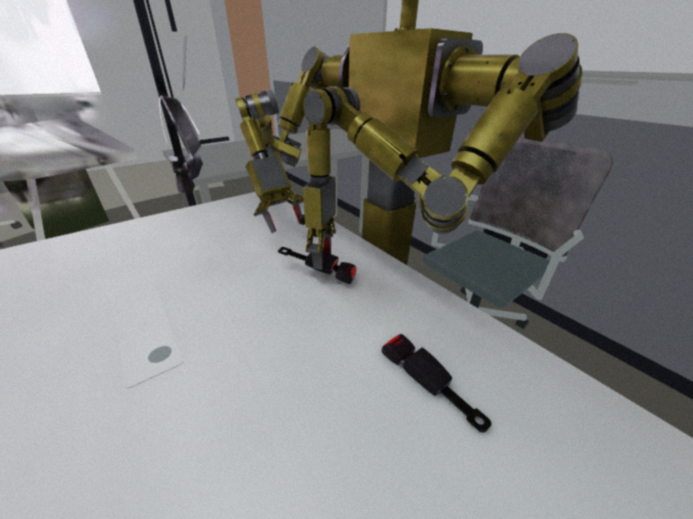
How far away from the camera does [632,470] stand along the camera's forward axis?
0.429 meters

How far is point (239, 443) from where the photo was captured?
0.453 meters

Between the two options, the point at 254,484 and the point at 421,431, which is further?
the point at 421,431

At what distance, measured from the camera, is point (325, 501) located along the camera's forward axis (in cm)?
39.5

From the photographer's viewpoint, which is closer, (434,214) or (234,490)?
(234,490)

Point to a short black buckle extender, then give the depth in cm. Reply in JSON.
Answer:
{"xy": [395, 348], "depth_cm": 57.0}

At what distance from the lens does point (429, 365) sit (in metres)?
0.537

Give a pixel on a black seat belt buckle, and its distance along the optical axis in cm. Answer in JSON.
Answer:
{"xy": [426, 376], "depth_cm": 52.1}

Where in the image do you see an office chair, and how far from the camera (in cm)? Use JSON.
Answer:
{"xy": [501, 266], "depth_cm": 136.2}

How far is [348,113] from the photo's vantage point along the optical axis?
58.6cm

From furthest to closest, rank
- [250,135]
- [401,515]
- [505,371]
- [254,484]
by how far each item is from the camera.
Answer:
[250,135] → [505,371] → [254,484] → [401,515]

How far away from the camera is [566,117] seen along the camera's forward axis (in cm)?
63.1

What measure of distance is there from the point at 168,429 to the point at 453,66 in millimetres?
916

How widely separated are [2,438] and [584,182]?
5.896 feet

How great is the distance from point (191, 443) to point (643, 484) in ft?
2.097

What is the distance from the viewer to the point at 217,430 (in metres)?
0.469

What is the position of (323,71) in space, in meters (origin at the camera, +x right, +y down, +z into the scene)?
(-0.081, -0.663, 1.070)

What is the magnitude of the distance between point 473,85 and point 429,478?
758mm

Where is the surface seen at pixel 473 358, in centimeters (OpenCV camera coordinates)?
(24.6, 19.2, 59.0)

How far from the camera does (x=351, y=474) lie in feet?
1.381
